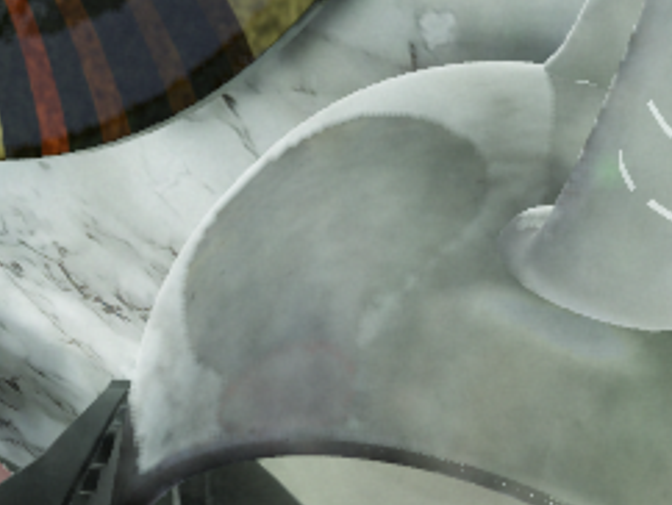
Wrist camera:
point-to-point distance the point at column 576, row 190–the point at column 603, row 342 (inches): 0.9
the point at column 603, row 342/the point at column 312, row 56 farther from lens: point at column 312, row 56
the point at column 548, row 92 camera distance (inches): 4.8
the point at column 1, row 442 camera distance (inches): 10.6
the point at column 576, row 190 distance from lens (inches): 2.9
